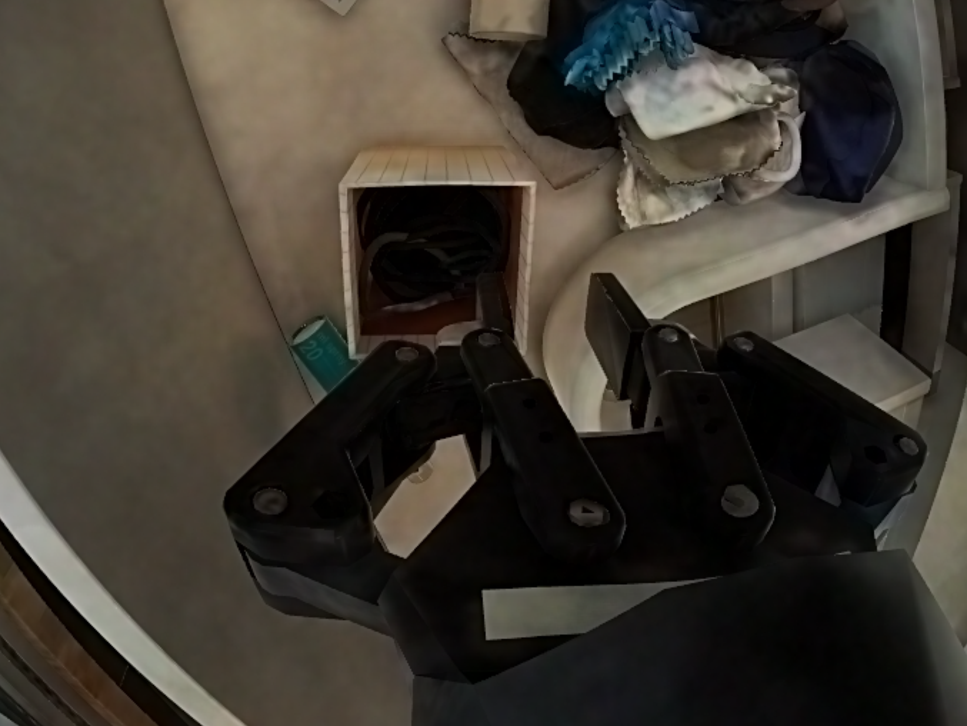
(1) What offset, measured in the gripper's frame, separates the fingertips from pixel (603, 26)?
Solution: Right: 0.028 metres, up: 0.082 metres and forward: 0.054 metres
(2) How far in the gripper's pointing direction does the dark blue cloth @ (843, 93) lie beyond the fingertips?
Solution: 0.053 metres
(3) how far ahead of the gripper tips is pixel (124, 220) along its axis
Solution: 0.009 metres
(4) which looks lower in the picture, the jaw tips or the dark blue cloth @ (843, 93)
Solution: The jaw tips
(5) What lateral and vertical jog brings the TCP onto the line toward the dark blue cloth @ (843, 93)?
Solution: Right: 0.141 metres and up: 0.068 metres
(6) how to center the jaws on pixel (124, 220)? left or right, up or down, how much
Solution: Left: 0.135 metres and up: 0.026 metres
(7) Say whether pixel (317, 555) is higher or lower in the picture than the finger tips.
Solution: Lower
